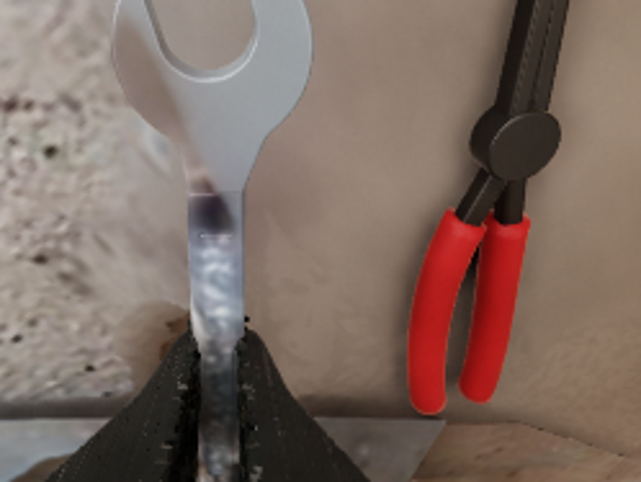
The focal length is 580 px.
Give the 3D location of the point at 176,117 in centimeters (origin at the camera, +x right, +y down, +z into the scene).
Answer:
(-2.6, -2.2, 9.7)

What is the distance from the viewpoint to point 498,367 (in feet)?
0.800

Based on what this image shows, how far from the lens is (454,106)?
182 mm

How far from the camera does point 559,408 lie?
0.305 meters

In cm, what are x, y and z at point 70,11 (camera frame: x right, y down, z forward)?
(-6.2, -5.6, 13.1)

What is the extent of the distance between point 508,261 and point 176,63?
0.148m

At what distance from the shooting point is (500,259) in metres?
0.209

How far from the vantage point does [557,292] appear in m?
0.251

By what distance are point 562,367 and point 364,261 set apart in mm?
127

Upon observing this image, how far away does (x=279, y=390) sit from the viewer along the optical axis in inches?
4.34

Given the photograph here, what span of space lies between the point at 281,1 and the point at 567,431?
11.55 inches

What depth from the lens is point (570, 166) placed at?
21.2 cm

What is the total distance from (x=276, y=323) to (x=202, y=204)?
112 mm

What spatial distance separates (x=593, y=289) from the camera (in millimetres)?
257
